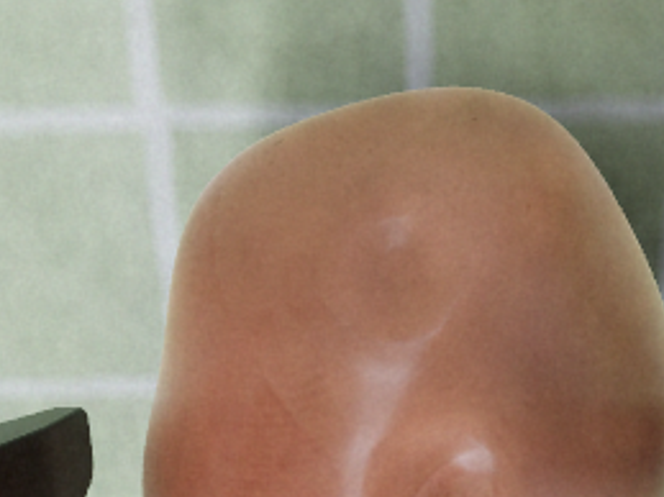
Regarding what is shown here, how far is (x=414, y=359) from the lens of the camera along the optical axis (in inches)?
3.92

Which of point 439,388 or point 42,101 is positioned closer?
point 439,388

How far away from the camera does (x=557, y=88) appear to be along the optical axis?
0.148 m

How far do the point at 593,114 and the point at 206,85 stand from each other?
56 millimetres

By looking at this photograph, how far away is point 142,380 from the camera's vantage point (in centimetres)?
17.5

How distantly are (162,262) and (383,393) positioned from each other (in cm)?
7.3

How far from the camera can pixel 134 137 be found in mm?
156

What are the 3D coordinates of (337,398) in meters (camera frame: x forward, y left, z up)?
(0.103, -0.001, -0.015)

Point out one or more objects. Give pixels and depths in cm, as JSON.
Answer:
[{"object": "pinkish-orange potato", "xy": [490, 411], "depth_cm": 9.9}]

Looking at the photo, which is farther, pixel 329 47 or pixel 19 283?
pixel 19 283

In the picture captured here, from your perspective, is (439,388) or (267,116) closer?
(439,388)

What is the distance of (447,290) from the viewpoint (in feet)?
0.328

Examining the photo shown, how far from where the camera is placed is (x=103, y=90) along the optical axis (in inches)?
6.01

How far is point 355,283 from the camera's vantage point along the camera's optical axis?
0.104 m

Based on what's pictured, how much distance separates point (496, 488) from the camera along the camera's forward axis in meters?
0.103

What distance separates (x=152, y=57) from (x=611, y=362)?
0.080 meters

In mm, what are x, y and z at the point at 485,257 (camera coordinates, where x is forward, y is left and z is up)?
(100, -15, -1)
